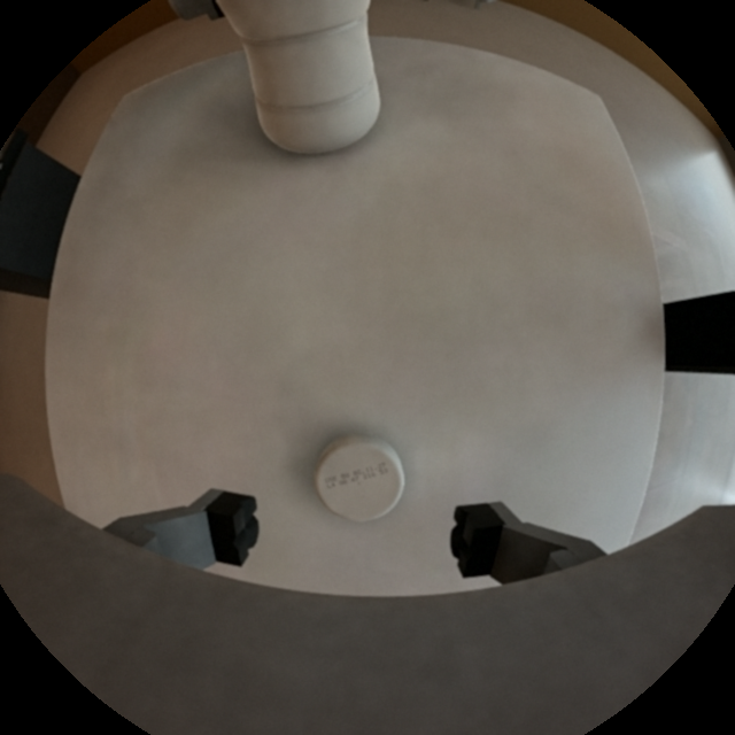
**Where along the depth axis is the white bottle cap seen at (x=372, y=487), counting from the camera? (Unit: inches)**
5 inches

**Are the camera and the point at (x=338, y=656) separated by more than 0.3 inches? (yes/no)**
Yes

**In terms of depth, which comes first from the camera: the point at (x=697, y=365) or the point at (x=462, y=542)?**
The point at (x=462, y=542)

